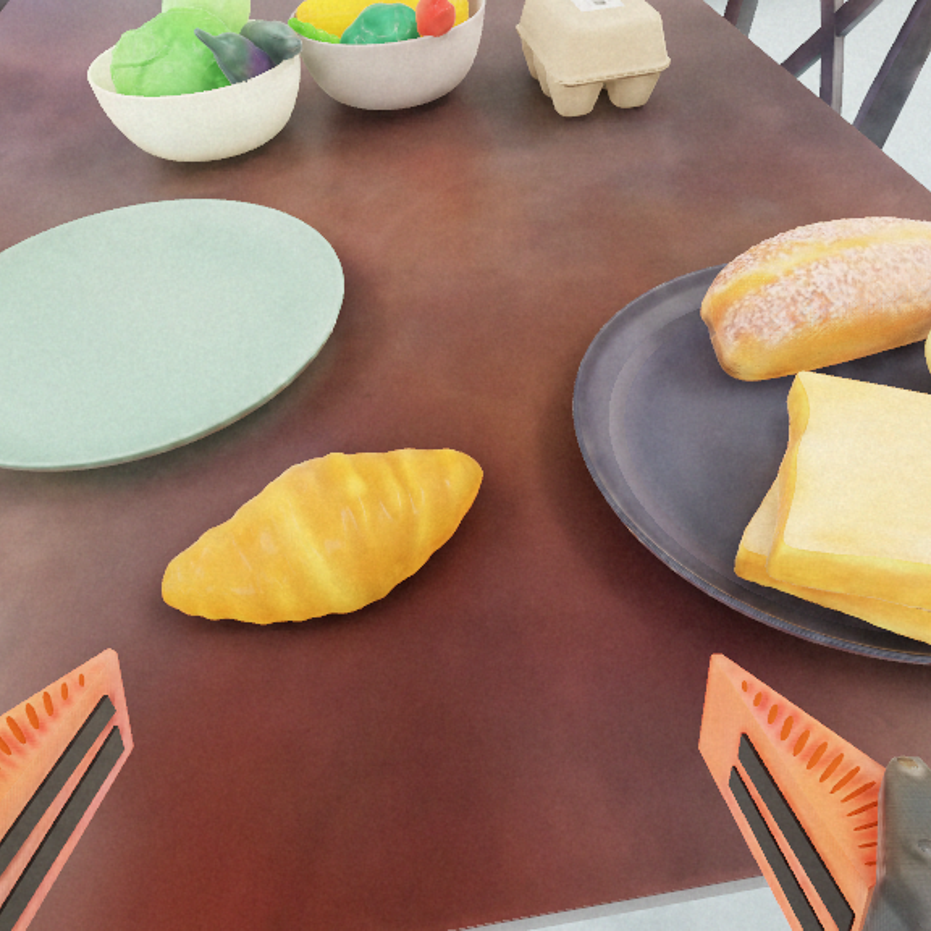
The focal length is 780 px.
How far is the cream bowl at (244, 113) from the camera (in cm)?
59.3
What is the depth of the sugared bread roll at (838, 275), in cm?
40.1
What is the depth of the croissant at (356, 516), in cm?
33.8
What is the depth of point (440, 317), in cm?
47.8
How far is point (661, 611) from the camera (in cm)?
32.6
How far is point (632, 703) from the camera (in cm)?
29.9
